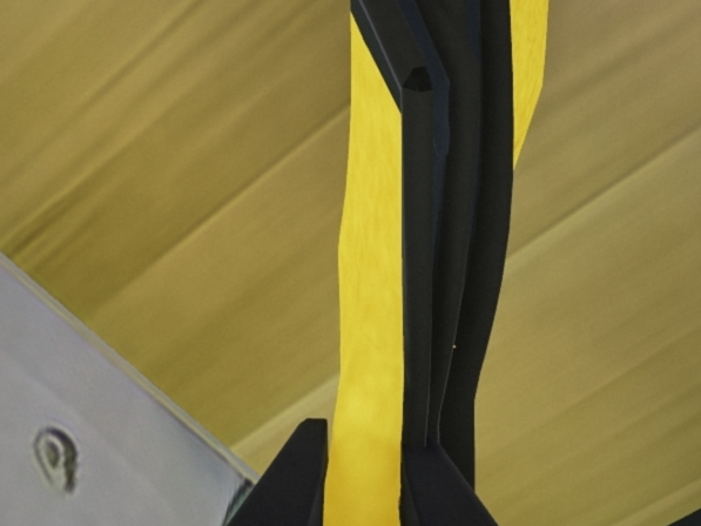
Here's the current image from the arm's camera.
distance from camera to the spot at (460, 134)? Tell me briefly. Maybe 9.6 cm.
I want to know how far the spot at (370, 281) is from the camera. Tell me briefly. Depth: 11.0 cm.
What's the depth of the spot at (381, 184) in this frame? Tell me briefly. Depth: 10.9 cm.
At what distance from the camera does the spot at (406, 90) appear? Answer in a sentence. Its depth is about 9.3 cm.
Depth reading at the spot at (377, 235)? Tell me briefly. Maybe 11.0 cm.
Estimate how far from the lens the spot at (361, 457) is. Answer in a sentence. It's roughly 10.2 cm from the lens.
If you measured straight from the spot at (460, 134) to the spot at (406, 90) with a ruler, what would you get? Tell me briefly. Just about 0.8 cm.
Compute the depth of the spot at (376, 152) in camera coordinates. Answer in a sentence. It's roughly 10.9 cm from the lens.
